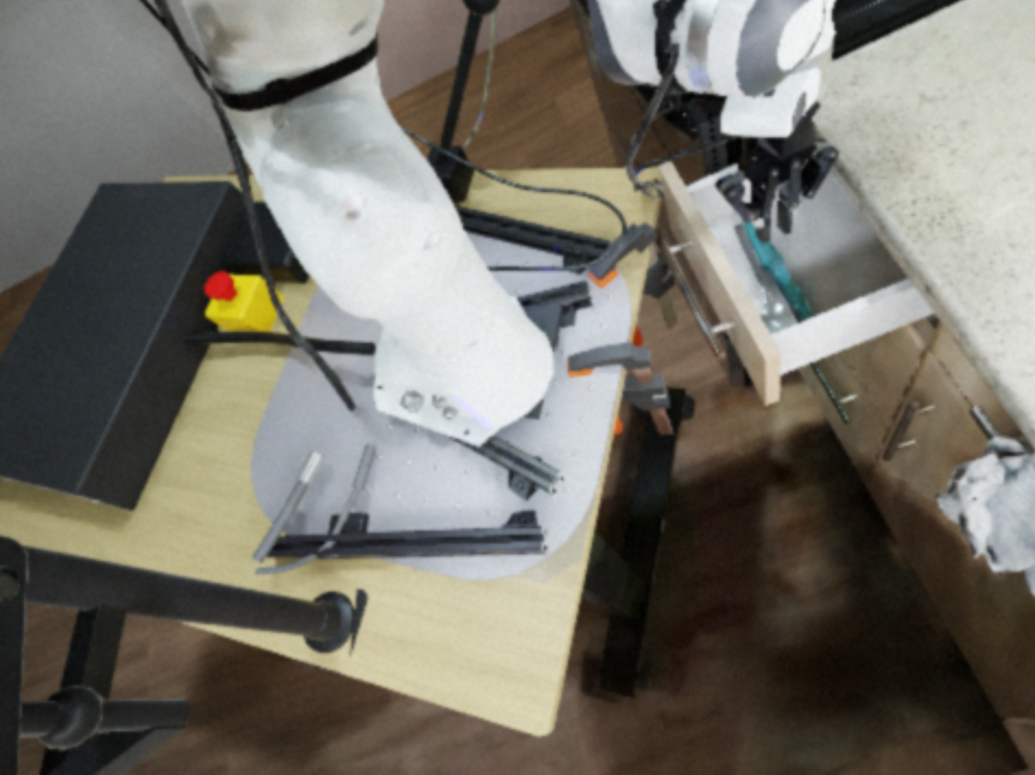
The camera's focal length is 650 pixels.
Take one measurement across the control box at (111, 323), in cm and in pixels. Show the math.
True size ≈ 47.7 cm
Edges: (37, 486), (176, 181)
Size in the image = sqrt((176 - 37)^2 + (486 - 181)^2) = 335 px
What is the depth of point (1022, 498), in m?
0.601
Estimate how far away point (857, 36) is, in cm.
75.6
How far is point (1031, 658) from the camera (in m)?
0.850
